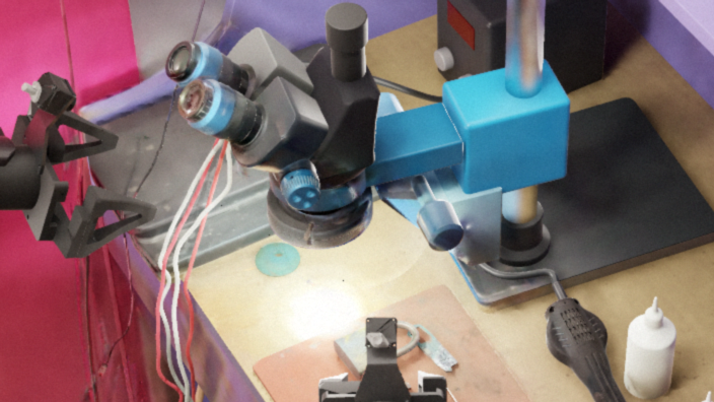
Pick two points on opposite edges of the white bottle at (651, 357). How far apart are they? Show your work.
Physical size ≈ 4.2 cm
Opposite edges: (625, 355), (673, 360)
Size in pixels = √((673 - 625)² + (360 - 355)²) = 48 px
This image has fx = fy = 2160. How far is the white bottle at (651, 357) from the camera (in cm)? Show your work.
Depth = focal length × physical size / size in pixels = 2160 × 4.2 / 48 = 189.0 cm
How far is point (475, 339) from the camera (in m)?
1.95
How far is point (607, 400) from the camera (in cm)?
187.7
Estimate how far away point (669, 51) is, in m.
2.21
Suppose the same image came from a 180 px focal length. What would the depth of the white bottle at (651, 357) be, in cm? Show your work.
Depth = focal length × physical size / size in pixels = 180 × 4.2 / 48 = 15.8 cm
